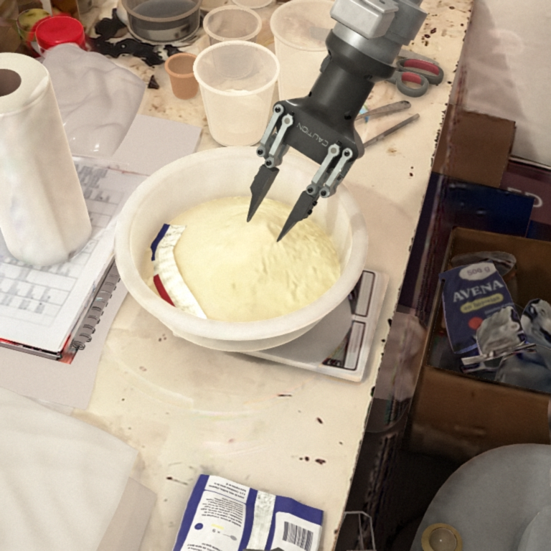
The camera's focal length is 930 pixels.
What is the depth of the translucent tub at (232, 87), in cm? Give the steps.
Actual size: about 13.6 cm
Edge pixels: (228, 40), (257, 142)
Size in pixels = sqrt((257 - 228)^2 + (142 - 40)^2) = 106 px
Depth = focal length * actual size / size in pixels = 930 * 13.6 / 106 = 119.3 cm
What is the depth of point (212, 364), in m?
1.015
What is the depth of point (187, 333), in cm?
93.2
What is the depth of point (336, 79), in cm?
82.7
